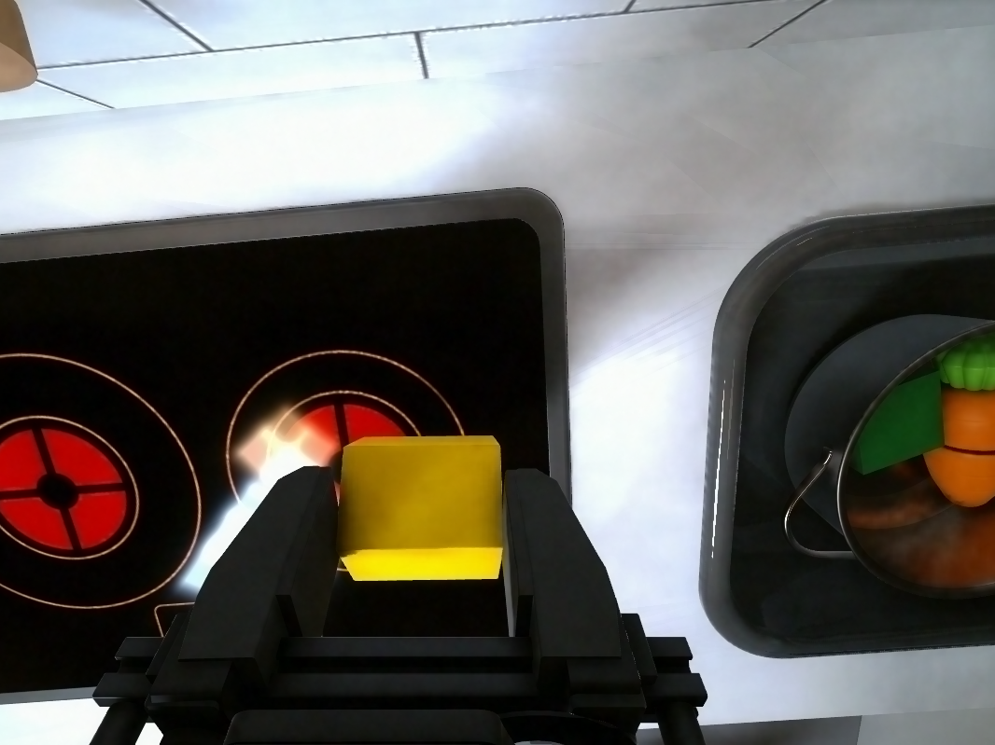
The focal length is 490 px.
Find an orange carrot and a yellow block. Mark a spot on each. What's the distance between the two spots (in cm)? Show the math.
Orange carrot: pixel (974, 470), depth ~ 21.6 cm
Yellow block: pixel (412, 513), depth ~ 11.8 cm
Offset across the image ~ 23.7 cm
Depth offset = 21.6 - 11.8 = 9.8 cm
Total distance = sqrt(offset across the image**2 + depth offset**2) = sqrt(23.7**2 + 9.8**2) = 25.6 cm
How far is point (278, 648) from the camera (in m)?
0.085
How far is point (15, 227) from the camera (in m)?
0.165
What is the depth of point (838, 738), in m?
0.381
